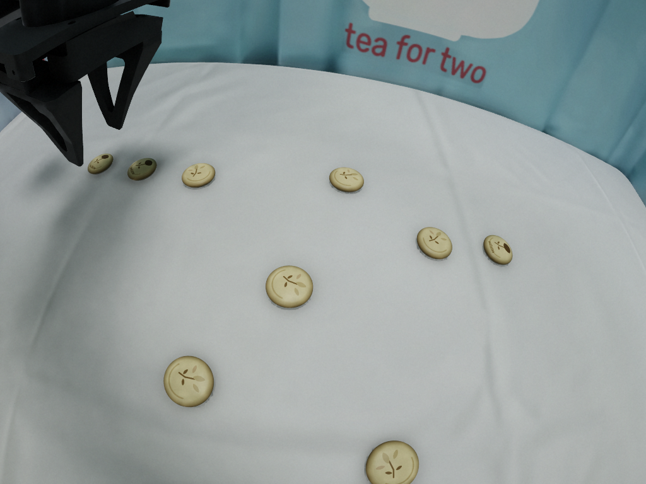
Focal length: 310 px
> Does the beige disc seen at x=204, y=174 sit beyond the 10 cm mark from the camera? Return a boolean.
true
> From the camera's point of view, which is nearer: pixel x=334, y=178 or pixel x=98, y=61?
pixel x=98, y=61
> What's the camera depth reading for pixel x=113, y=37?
10.2 cm
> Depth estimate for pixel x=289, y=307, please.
15.2 cm
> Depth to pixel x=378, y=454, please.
11.0 cm
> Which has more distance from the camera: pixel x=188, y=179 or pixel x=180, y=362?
pixel x=188, y=179
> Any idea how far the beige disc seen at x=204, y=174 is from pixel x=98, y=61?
10.9 cm
